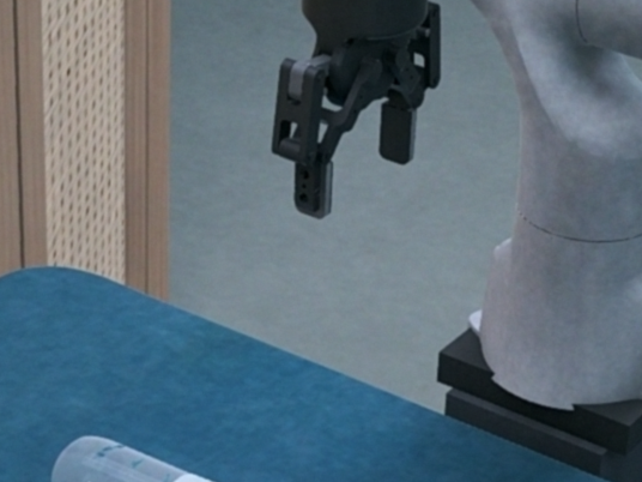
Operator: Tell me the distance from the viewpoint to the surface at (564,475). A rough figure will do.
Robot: 5 feet
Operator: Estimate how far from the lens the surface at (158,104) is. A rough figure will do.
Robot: 9 feet
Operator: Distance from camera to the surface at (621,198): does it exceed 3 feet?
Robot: Yes
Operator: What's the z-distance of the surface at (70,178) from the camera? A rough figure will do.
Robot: 8 feet
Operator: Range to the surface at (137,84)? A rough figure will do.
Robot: 9 feet
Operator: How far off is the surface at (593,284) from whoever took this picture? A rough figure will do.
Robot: 5 feet
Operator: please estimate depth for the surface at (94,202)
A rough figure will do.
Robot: 9 feet
